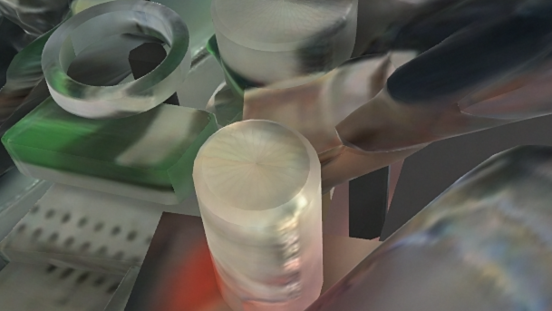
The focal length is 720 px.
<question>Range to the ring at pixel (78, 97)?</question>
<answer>That's 38.5 cm.</answer>
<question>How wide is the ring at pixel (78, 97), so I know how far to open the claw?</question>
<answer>Best guess: 8.1 cm.</answer>
